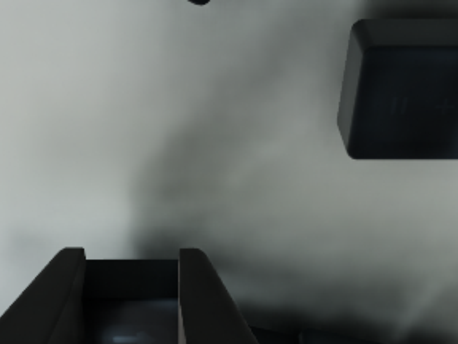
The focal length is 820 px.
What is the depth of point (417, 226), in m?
0.122
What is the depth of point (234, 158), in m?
0.114
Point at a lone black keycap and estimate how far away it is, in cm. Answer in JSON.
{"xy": [399, 69], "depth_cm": 9.5}
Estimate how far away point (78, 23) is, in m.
0.101
